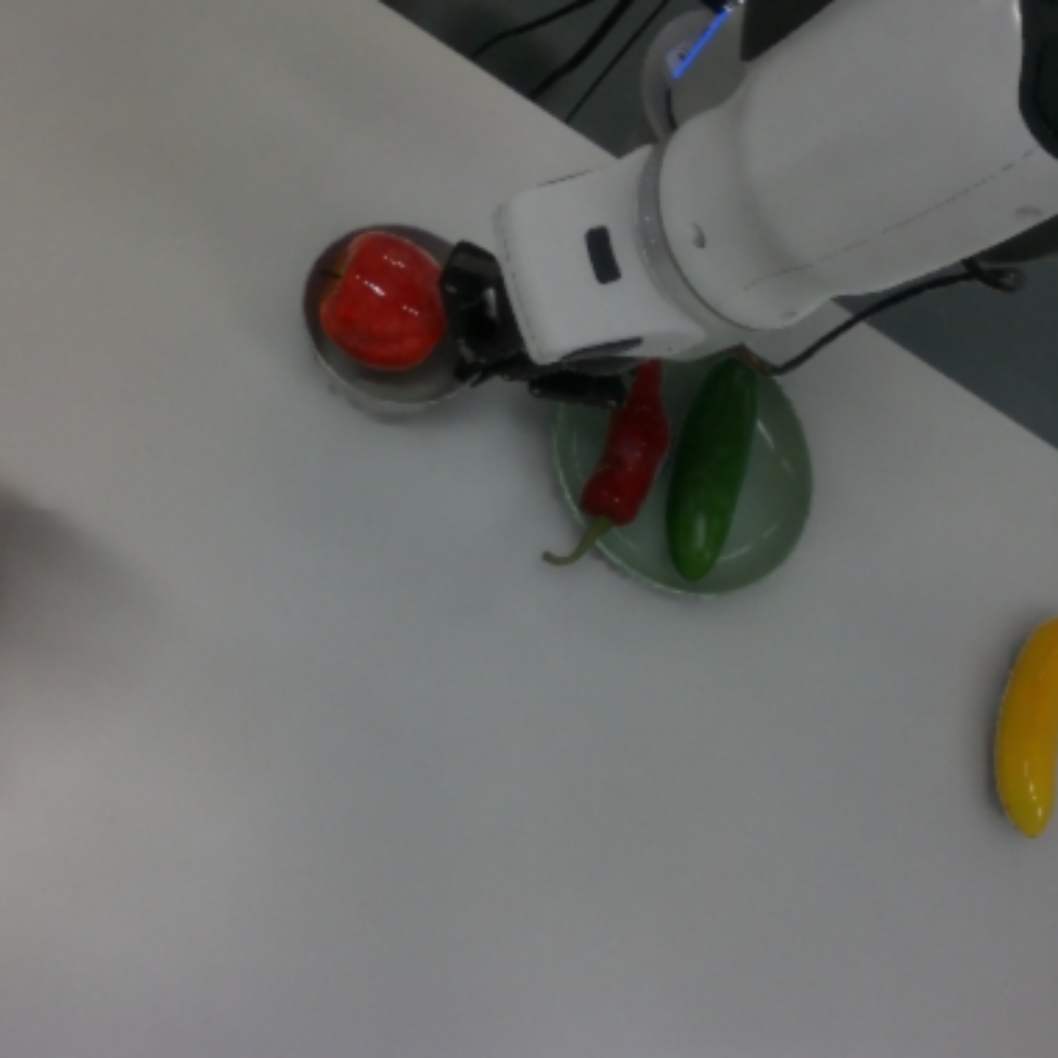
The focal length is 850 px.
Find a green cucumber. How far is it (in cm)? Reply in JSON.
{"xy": [697, 485], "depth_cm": 55.8}
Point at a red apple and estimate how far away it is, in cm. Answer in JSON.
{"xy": [366, 307], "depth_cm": 47.7}
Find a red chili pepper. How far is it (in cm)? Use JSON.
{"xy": [625, 438], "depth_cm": 54.9}
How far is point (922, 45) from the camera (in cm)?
22.5
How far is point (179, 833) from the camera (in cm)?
46.0
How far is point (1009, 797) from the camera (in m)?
0.589
